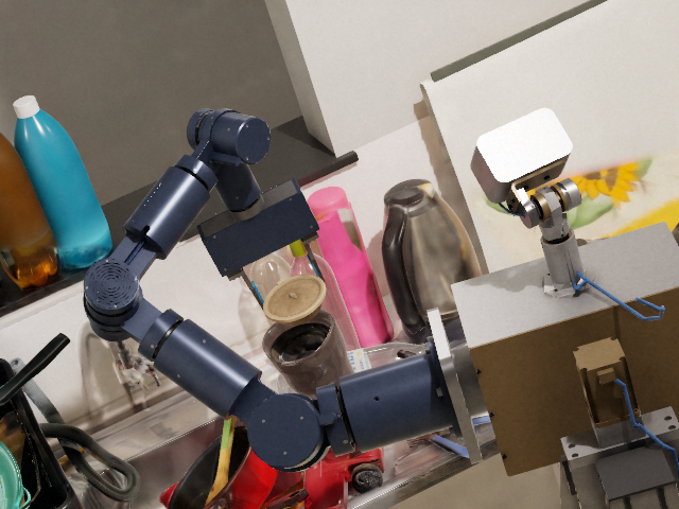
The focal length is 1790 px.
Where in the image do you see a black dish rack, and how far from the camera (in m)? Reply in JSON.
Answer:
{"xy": [33, 450], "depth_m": 2.632}

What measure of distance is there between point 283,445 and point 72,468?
0.860 meters

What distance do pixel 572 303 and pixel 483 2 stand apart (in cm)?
98.9

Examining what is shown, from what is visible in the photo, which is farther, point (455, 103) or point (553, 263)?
point (455, 103)

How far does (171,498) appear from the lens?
2.895 meters

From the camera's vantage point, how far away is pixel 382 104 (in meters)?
3.070

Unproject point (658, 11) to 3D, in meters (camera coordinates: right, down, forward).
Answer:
(0.555, -0.424, 3.115)

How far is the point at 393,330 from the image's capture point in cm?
309.3

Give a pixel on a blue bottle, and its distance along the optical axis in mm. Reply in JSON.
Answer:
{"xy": [85, 221], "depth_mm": 2953}

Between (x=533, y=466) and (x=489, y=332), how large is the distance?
0.198 m

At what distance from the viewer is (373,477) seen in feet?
8.891

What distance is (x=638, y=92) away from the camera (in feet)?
10.314

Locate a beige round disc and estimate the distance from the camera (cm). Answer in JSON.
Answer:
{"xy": [281, 310], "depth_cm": 264.4}

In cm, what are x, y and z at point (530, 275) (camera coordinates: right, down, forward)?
(24.7, 2.7, 230.8)

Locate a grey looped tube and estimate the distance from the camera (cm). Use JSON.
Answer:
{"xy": [108, 490], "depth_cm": 291.1}

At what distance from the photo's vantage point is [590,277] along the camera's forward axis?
7.382 feet

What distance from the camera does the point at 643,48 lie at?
3.124 meters

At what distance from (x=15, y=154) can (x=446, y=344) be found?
0.946m

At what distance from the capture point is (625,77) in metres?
3.127

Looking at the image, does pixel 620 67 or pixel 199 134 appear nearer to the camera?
pixel 199 134

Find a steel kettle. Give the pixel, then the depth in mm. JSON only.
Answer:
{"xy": [433, 245], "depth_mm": 2951}

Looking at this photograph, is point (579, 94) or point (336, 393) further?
point (579, 94)
